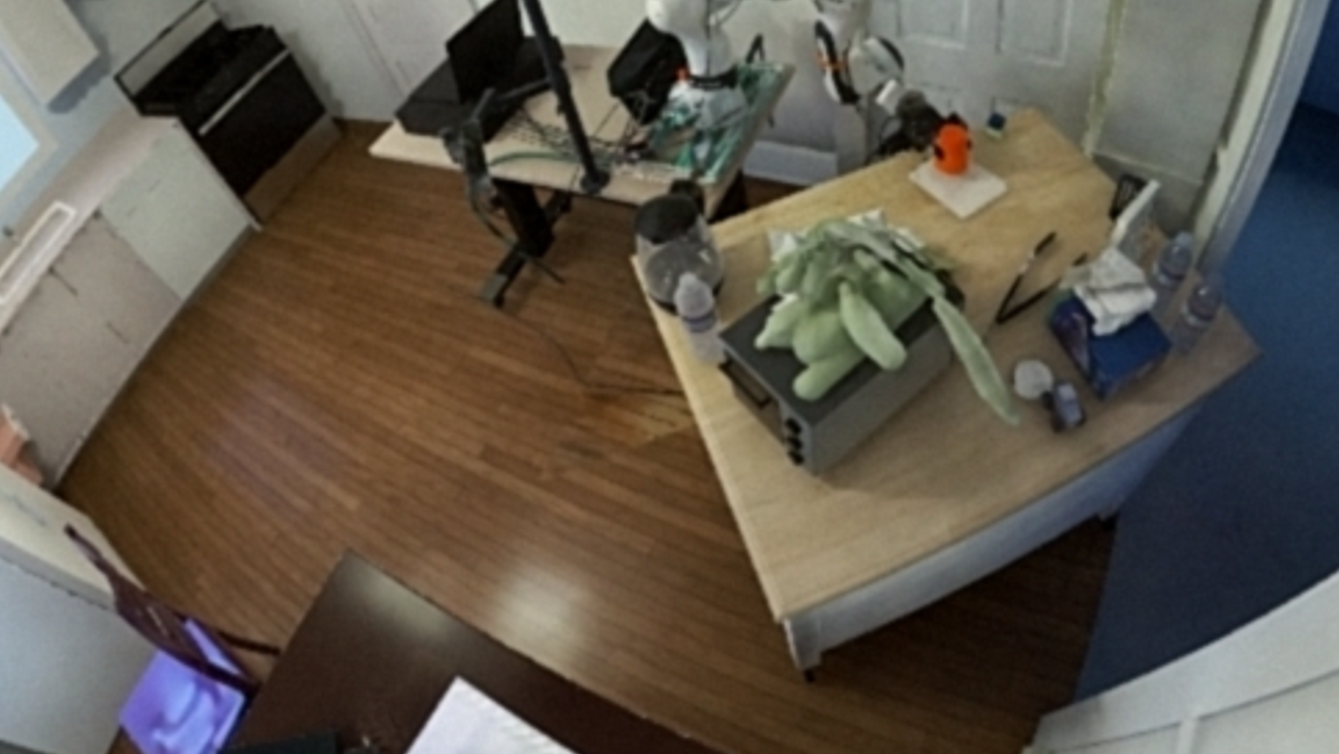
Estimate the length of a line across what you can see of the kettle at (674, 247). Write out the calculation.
Real size ~ 14.0 cm
Edges: (638, 258), (715, 236)
Size in the image = sqrt((715 - 638)**2 + (258 - 236)**2) = 80 px
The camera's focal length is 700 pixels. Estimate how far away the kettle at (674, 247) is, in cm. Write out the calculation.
Depth = focal length * real size / size in the image = 700 * 14.0 / 80 = 122.5 cm
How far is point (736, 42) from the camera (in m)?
2.388
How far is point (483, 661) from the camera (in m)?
1.155
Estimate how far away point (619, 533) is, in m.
2.058
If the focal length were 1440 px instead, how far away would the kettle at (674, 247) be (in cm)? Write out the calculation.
Depth = focal length * real size / size in the image = 1440 * 14.0 / 80 = 252.0 cm
